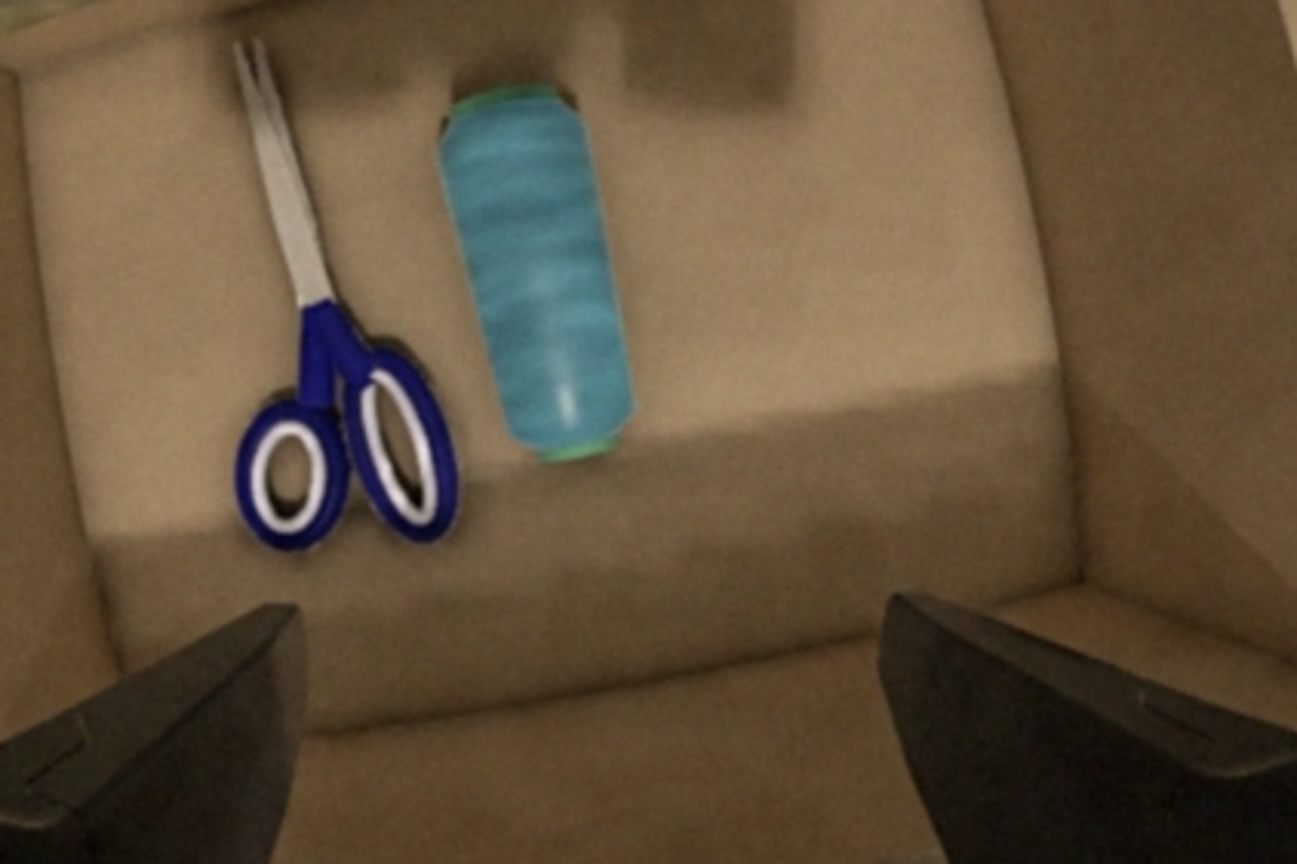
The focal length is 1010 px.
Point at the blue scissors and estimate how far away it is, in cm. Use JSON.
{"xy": [321, 348], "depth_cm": 34.7}
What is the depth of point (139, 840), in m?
0.066
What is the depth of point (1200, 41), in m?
0.220
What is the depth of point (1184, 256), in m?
0.255
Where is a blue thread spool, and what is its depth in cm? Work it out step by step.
Pixel: (533, 164)
Opposite edges: (501, 89), (574, 457)
Apparent span = √((574 − 501)² + (457 − 89)²) = 375 px
Physical span ≈ 12.1 cm
Distance from the camera = focal length × physical span ÷ apparent span = 1010 × 12.1 ÷ 375 = 32.6 cm
